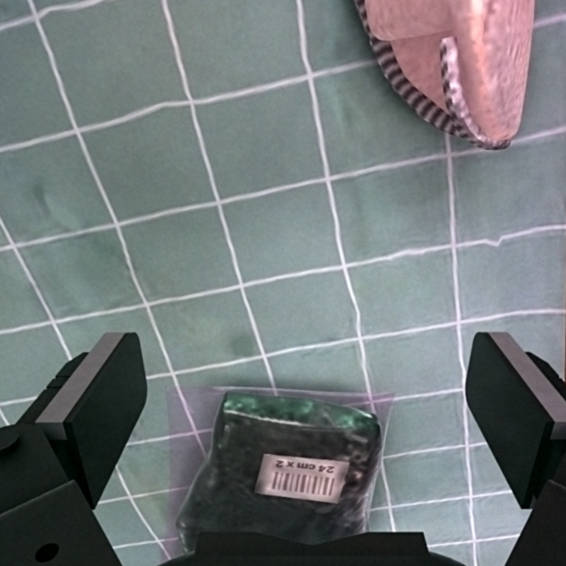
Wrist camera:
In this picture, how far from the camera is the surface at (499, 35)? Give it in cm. Depth: 12.6 cm.
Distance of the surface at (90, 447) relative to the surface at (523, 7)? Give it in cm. Somewhere around 15.4 cm.
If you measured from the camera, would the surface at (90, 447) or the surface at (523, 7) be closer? It looks like the surface at (90, 447) is nearer.
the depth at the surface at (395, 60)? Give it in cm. The camera is 17.0 cm from the surface at (395, 60).
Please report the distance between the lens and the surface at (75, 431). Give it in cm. 8.6 cm or so.
